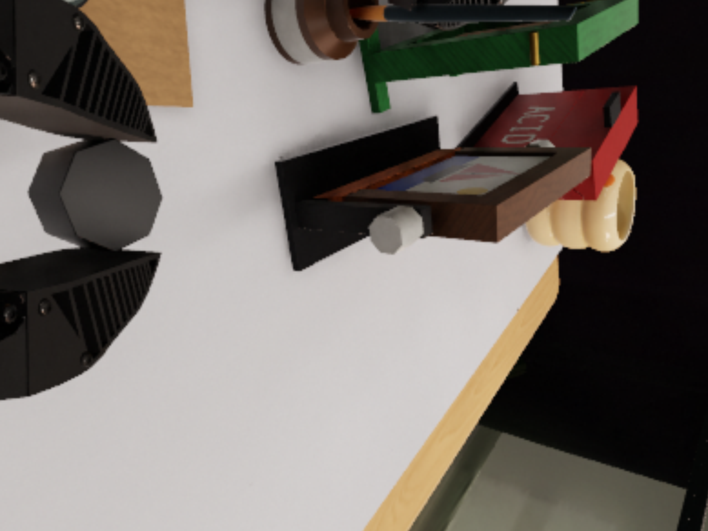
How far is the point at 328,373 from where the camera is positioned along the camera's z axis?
418 mm

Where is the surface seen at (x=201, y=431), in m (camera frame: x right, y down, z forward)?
(-0.086, 0.094, 0.330)

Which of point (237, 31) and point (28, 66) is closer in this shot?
point (28, 66)

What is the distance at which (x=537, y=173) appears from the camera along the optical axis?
1.149 feet

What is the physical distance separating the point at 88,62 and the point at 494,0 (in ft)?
0.759

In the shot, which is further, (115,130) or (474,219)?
(474,219)

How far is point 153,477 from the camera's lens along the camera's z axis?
307mm

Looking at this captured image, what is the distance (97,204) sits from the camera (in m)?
0.164

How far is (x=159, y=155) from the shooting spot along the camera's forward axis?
11.48 inches

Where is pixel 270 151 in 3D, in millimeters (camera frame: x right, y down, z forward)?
(-50, -68, 351)

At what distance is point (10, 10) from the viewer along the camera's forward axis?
0.111 metres

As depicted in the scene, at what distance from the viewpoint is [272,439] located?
1.238 feet

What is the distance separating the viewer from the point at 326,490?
0.430 meters

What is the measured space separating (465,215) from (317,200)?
3.86 inches

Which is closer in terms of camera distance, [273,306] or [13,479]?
[13,479]

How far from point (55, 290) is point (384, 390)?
0.376m

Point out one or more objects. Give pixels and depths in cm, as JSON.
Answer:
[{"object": "stopper", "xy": [91, 182], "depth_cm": 16.3}, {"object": "brush", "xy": [556, 13], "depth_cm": 23.0}, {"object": "round container", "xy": [312, 13], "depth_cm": 32.0}, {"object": "wooden strip", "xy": [399, 173], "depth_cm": 39.8}]

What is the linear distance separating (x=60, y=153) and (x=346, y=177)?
25.2cm
